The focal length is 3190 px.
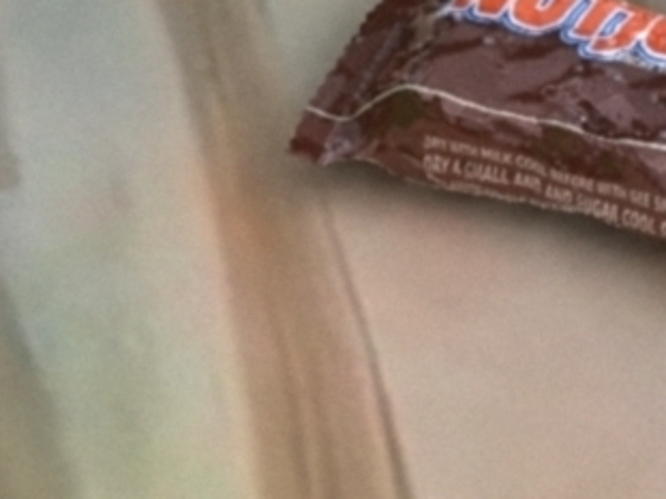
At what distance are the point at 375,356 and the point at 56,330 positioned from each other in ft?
0.156

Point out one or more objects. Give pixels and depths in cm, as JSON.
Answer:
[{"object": "brown candy bar", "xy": [510, 50], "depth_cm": 47.8}]

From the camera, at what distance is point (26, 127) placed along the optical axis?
501mm

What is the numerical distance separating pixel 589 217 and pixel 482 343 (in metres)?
0.030

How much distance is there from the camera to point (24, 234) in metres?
0.484

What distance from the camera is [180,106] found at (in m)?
0.503

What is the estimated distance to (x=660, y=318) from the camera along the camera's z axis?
1.521ft

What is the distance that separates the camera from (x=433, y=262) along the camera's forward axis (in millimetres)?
475

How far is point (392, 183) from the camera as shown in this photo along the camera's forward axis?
48.7 centimetres

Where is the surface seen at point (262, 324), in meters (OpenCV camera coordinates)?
(-0.010, 0.011, 0.468)

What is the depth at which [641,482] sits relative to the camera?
1.449 ft

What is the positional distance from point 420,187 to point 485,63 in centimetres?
2.3

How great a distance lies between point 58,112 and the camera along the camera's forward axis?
1.651ft

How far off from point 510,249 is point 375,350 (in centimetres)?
2.8

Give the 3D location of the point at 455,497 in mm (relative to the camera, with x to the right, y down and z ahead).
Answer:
(17, 34, 442)
